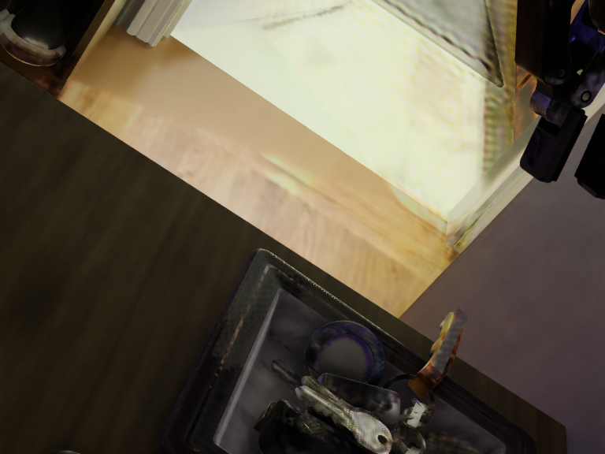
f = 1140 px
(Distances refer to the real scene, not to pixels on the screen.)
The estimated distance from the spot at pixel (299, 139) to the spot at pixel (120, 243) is 1.76m.
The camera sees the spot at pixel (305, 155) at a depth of 2.23m.
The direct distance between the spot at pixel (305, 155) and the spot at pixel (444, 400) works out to 1.72m.
